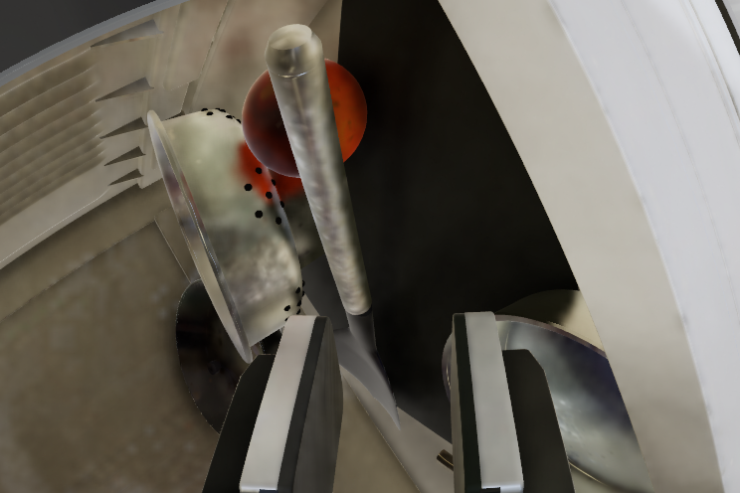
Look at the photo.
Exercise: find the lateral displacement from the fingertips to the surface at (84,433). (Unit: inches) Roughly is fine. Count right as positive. -8
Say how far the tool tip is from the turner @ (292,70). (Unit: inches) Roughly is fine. 2
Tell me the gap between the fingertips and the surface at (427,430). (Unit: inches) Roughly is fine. 8
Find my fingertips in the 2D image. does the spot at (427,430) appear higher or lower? lower
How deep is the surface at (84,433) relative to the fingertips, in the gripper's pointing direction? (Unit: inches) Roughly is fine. 3
